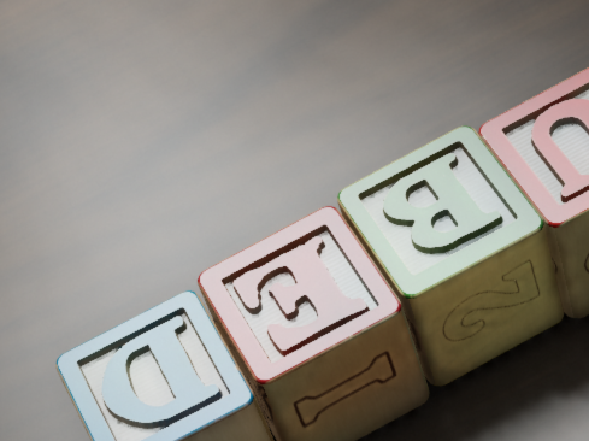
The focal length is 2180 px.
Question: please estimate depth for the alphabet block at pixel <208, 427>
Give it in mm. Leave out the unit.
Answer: 386

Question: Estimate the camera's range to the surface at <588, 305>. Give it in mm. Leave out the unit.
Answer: 416

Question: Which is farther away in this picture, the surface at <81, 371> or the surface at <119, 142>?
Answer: surface at <119, 142>

